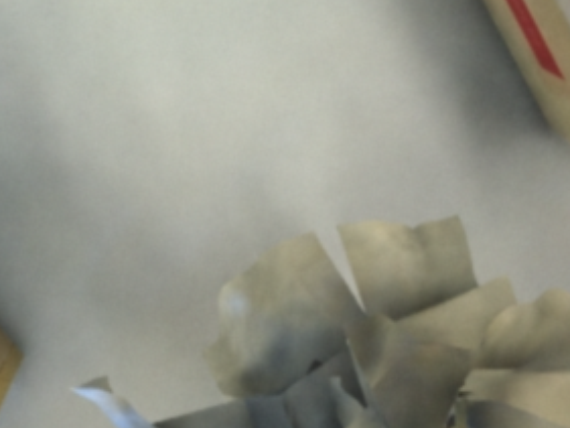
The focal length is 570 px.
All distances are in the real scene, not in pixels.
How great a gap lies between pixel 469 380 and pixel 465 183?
16.4cm

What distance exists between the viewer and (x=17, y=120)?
22.6cm

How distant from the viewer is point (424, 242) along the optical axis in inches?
7.16

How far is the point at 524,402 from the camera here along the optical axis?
102mm

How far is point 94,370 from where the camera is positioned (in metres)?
0.296

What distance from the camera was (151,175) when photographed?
9.60 inches

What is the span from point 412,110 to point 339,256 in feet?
0.243

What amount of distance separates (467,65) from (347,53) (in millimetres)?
47

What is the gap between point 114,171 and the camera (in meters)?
0.241

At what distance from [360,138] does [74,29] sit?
4.91 inches

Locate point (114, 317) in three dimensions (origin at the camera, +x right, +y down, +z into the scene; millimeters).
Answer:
(-83, 49, 280)

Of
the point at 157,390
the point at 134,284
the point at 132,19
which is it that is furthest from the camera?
the point at 157,390

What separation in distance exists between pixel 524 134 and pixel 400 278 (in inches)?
4.20

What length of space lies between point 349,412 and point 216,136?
0.128 m

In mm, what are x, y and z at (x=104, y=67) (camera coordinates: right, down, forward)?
(-73, -59, 218)

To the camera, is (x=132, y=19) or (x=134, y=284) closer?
(x=132, y=19)

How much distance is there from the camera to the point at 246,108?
0.232 metres

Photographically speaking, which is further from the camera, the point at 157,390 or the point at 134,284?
the point at 157,390

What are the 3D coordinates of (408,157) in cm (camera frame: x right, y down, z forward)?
(5.0, -2.5, 24.9)

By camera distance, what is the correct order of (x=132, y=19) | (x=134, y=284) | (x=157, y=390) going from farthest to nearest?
(x=157, y=390) > (x=134, y=284) > (x=132, y=19)

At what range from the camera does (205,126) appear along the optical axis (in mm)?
234

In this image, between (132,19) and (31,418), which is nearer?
(132,19)

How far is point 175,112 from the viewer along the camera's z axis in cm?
23.0
